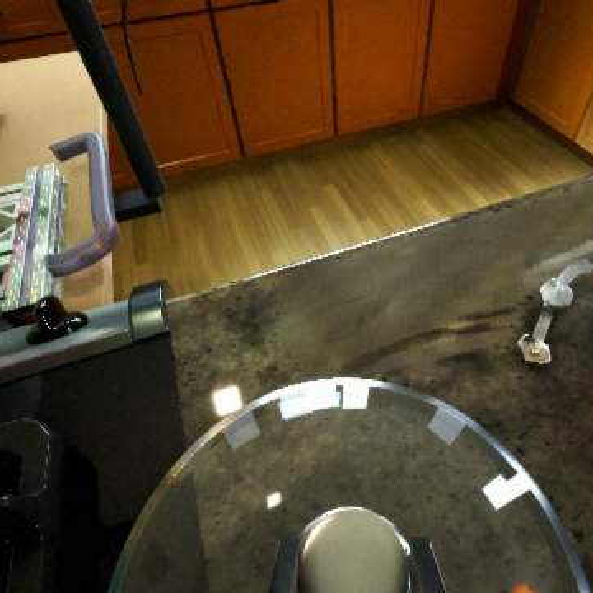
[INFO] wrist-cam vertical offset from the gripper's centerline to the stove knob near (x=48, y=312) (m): up by 0.070
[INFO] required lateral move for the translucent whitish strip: right
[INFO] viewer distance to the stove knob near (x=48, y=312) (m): 0.331
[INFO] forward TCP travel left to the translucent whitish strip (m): 0.160
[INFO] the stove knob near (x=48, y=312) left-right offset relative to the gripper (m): left by 0.232
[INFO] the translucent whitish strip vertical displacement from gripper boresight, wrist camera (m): up by 0.084
